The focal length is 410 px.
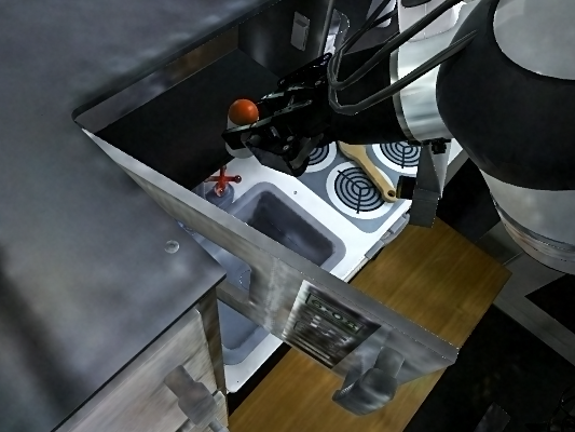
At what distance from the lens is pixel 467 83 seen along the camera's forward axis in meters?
0.15

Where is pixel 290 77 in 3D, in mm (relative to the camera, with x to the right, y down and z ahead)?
(3, -132, 390)

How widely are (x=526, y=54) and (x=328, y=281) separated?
134mm

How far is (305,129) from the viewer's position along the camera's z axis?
32.8 centimetres

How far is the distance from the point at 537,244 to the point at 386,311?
0.277 ft

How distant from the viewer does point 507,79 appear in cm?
13.8

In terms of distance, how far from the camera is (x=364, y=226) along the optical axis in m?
0.66

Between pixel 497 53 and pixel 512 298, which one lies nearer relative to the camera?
pixel 497 53

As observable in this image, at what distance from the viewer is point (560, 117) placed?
129mm

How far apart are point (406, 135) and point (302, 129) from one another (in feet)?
0.26

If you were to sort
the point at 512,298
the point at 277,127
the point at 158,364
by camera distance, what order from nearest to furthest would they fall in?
the point at 158,364 → the point at 277,127 → the point at 512,298

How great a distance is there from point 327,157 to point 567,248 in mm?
540

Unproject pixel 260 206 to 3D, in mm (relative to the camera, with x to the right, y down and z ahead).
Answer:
(-47, -16, 703)

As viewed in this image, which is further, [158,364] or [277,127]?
[277,127]

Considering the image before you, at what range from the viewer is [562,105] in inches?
5.02

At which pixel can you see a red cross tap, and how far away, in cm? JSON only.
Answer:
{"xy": [220, 178], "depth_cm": 60.3}

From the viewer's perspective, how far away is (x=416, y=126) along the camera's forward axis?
0.932ft

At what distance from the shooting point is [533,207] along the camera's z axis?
18.0 cm
